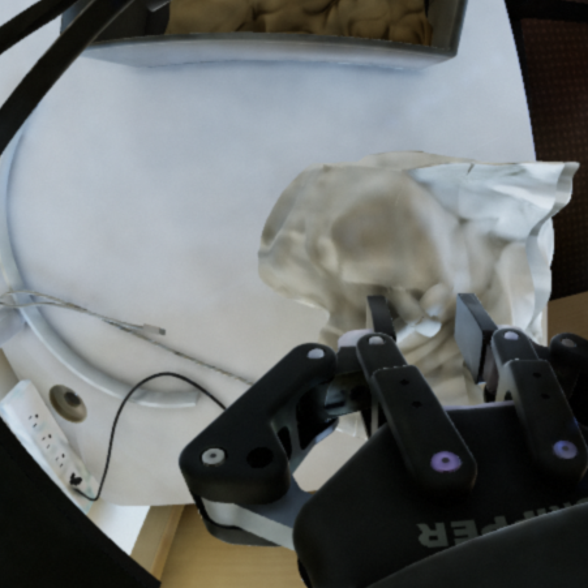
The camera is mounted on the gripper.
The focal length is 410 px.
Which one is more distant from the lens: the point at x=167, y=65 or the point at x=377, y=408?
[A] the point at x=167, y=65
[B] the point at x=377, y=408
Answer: A
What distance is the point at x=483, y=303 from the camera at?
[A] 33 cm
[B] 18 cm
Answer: B
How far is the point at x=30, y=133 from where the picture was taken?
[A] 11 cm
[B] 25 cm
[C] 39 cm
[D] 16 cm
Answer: C
